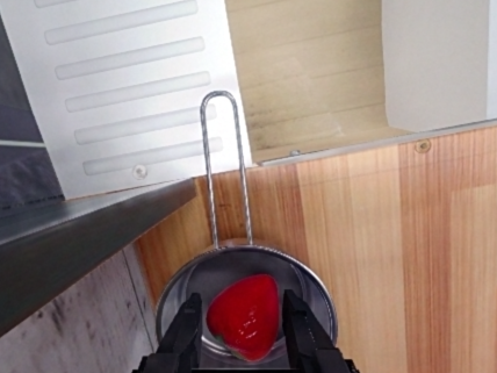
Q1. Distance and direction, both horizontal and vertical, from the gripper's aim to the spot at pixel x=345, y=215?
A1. Roughly 6.4cm to the right and 4.6cm up.

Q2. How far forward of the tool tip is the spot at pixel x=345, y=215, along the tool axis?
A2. About 2.6cm, forward only.

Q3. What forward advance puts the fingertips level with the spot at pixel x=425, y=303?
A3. Approx. 1.4cm.

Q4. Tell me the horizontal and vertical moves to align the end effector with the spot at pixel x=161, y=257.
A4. It needs 5.2cm to the left and 1.8cm up.

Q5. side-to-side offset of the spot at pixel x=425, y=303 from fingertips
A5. Approximately 12.3cm to the right.

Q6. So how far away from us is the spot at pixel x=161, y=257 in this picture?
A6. Close to 14.6cm.

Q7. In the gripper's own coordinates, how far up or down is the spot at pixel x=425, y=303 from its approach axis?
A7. Go 1.3cm down.

